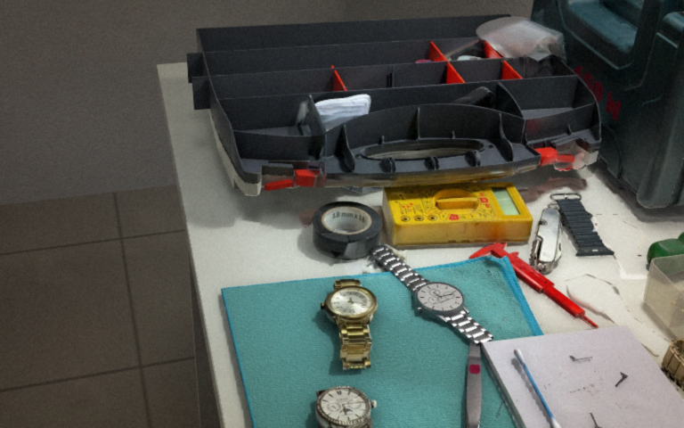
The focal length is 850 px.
What's the distance to the gold watch @ (x=354, y=333) from the camera position?
Answer: 0.618 m
What's the distance to the red plastic caliper @ (x=557, y=298) from the camera position?
Answer: 0.680 m
What's the distance to the silver watch @ (x=434, y=295) from the camera position?
Answer: 0.661 m
